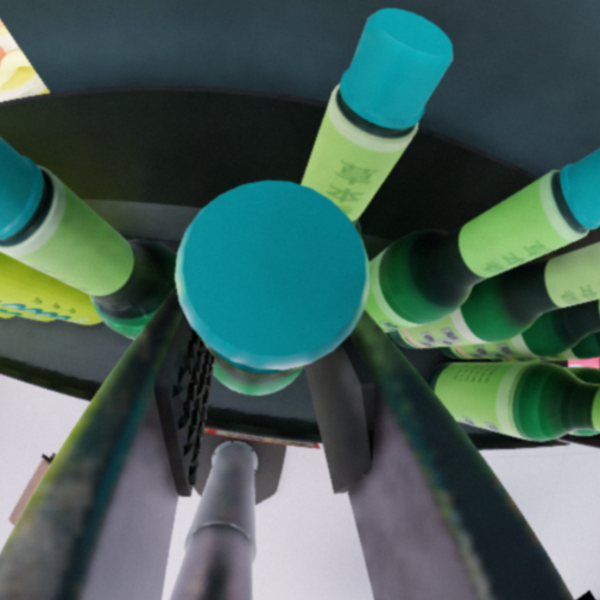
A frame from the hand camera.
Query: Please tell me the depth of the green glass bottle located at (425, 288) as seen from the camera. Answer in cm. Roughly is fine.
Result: 14 centimeters
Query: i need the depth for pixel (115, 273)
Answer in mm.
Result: 91 millimeters
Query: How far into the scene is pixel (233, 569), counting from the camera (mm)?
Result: 482 millimeters
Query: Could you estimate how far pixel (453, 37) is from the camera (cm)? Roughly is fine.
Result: 8 centimeters
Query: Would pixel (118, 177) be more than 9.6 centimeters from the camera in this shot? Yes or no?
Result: yes
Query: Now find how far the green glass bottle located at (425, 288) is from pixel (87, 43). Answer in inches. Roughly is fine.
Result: 7 inches
